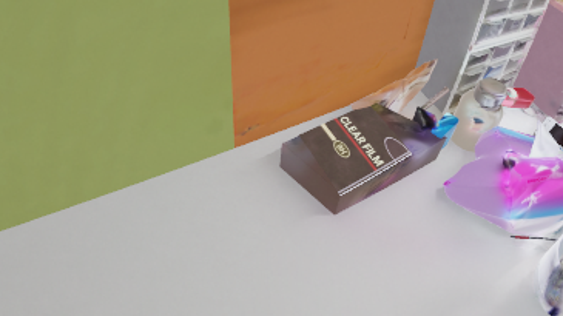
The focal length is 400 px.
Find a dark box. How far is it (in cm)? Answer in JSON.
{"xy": [386, 153], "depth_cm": 40.7}
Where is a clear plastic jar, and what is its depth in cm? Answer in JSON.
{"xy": [560, 281], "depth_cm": 27.6}
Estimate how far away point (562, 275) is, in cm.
27.4
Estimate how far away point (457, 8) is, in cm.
42.3
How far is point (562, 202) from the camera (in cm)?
33.1
